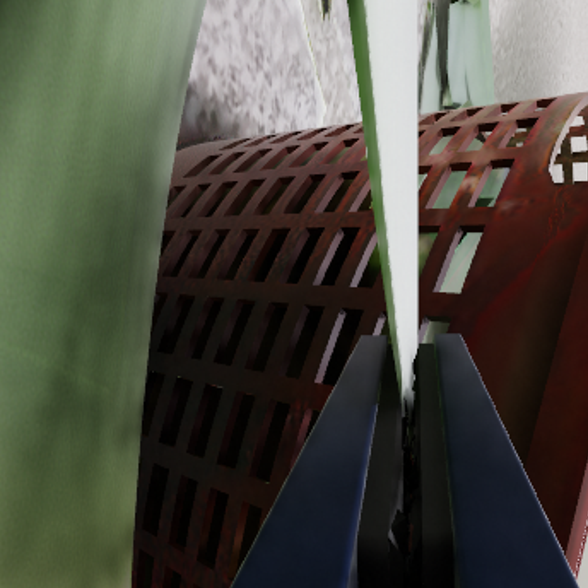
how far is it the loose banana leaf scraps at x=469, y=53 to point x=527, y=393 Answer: Roughly 585 millimeters in a straight line.
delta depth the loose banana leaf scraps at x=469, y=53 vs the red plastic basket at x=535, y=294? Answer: The loose banana leaf scraps at x=469, y=53 sits 502 millimeters further back.
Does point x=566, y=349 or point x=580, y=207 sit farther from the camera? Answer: point x=580, y=207
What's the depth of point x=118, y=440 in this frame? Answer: Around 170 millimeters.
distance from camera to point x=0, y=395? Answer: Estimated at 138 millimeters.
